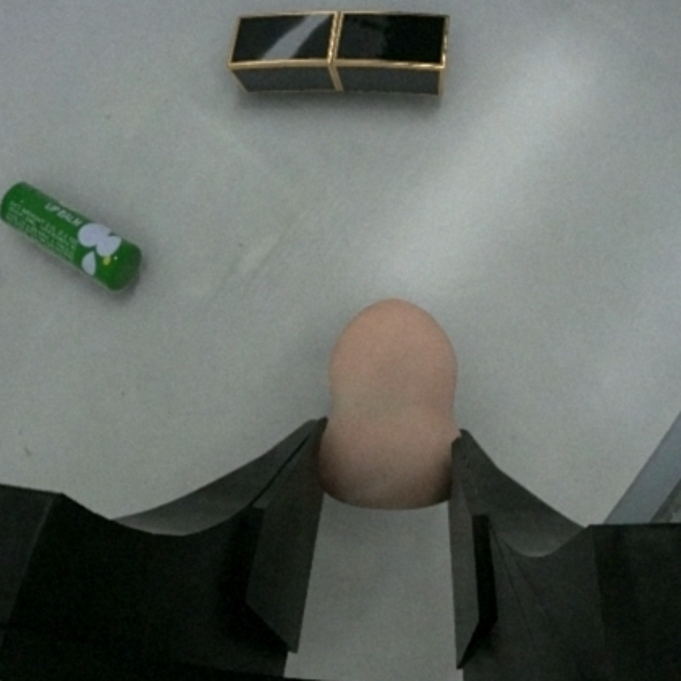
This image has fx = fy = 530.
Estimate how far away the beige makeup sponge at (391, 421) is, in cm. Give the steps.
Physical size: about 5.2 cm
Opposite edges: (382, 509), (405, 301)
Size in pixels = sqrt((405 - 382)^2 + (509 - 301)^2) = 209 px
Depth = focal length * physical size / size in pixels = 530 * 5.2 / 209 = 13.2 cm
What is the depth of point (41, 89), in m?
0.165
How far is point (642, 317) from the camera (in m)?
0.181
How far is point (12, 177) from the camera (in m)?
0.172
